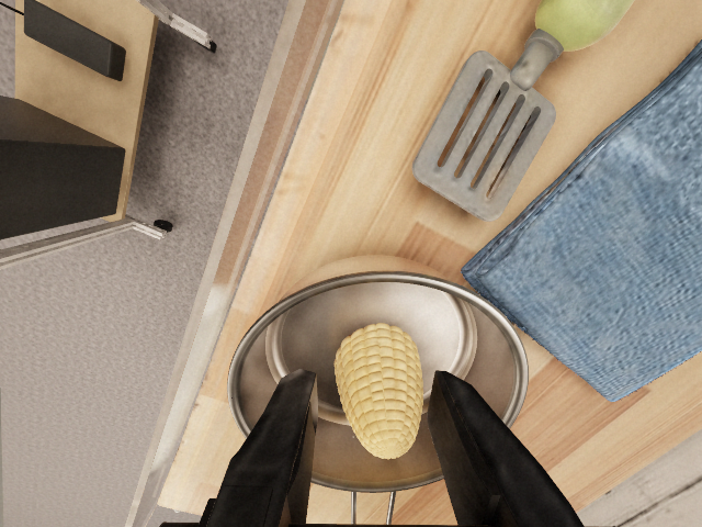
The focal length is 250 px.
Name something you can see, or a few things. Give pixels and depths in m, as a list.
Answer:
- slotted spatula (566, 31): 0.059 m

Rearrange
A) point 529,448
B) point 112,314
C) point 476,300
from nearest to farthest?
1. point 476,300
2. point 529,448
3. point 112,314

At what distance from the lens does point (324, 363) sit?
11.1cm

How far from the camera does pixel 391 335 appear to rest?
9.6 cm

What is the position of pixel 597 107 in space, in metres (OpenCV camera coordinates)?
(0.076, -0.048, 0.077)

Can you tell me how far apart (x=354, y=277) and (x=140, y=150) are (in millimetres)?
815

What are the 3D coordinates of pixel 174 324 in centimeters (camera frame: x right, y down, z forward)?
(-57.6, 19.9, 81.2)

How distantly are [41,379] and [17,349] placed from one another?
13.5 cm

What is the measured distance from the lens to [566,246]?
85mm

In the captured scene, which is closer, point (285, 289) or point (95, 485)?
point (285, 289)

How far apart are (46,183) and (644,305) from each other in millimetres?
719

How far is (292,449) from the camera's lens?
6.1 centimetres

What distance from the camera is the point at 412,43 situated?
70 mm

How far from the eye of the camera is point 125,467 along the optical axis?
3.552 feet

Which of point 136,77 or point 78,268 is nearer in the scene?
point 136,77

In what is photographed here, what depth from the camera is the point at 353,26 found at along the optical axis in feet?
0.225

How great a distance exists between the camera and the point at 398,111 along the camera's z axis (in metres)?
0.076

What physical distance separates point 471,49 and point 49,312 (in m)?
1.239
